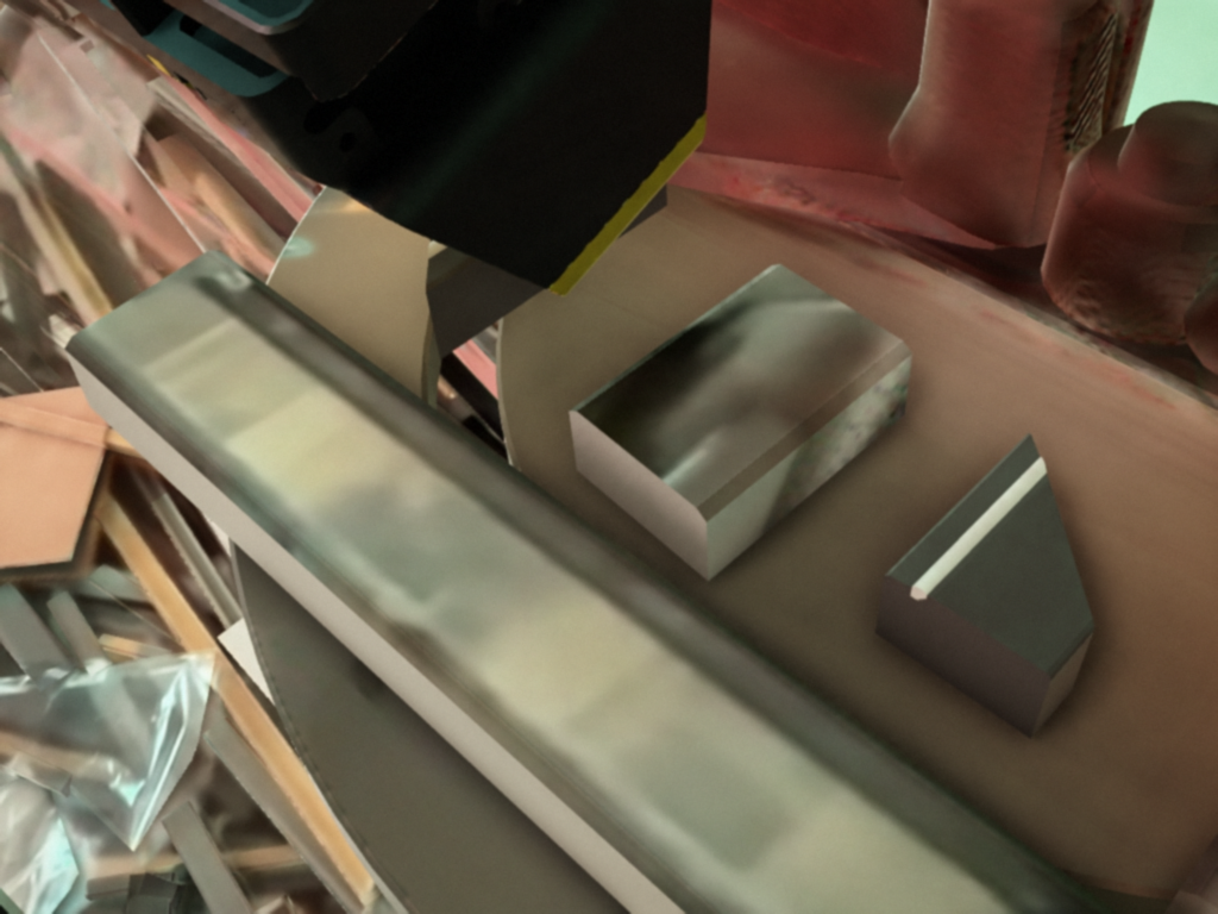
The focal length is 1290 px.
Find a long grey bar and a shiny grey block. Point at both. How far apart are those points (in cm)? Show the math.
Long grey bar: pixel (250, 407), depth ≈ 21.9 cm
Shiny grey block: pixel (647, 445), depth ≈ 20.8 cm
Difference across the image ≈ 6.7 cm
Depth difference = 21.9 - 20.8 = 1.1 cm
Distance = √(difference across the image² + depth difference²) = √(6.7² + 1.1²) = 6.8 cm
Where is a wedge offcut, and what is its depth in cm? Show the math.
Position in the image: (992, 558)
Edges: (939, 520), (1081, 662)
Span in pixels = √((1081 - 939)² + (662 - 520)²) = 201 px
Real span ≈ 2.9 cm
Depth = focal length · real span / span in pixels = 1290 · 2.9 / 201 = 18.6 cm
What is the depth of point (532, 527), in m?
0.20
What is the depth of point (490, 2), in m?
0.15
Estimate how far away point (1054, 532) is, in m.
0.19
